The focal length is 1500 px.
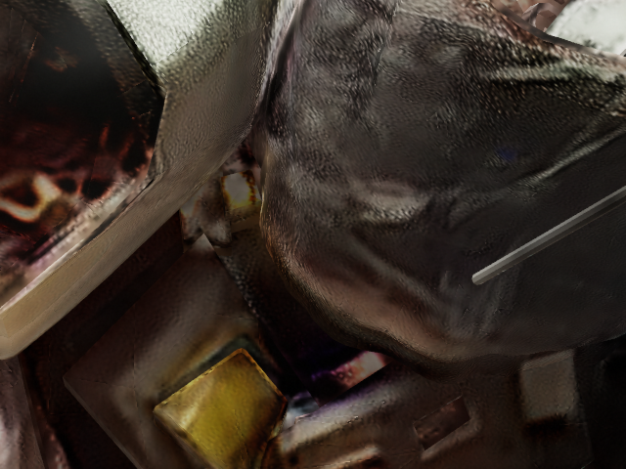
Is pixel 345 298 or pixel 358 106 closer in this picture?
pixel 358 106

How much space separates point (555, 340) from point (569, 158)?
0.460 feet

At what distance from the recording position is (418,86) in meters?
0.64

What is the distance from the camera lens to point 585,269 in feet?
2.29

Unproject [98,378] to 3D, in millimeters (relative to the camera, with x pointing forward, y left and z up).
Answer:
(749, 107, -72)

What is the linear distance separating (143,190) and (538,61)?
174 millimetres

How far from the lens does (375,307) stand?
704mm

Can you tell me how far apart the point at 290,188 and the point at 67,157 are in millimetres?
121

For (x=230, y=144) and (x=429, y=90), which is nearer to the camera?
(x=429, y=90)

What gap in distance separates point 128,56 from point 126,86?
14 mm

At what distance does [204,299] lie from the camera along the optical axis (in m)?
0.77

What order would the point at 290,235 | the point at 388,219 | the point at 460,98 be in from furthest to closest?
the point at 290,235, the point at 388,219, the point at 460,98

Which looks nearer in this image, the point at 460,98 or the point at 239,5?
the point at 460,98

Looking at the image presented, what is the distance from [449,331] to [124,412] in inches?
6.80

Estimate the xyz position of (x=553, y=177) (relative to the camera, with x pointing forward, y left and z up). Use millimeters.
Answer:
(639, -102, 24)

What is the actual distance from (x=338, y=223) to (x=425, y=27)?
121mm

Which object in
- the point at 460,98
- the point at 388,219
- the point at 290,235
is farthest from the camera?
the point at 290,235

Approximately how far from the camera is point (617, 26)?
0.62 metres

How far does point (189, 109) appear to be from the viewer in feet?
2.15

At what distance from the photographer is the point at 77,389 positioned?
74.8cm

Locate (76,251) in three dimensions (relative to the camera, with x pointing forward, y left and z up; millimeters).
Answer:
(625, 99, -7)

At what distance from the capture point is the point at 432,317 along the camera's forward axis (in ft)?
2.26

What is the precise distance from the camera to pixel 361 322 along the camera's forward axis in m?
0.71
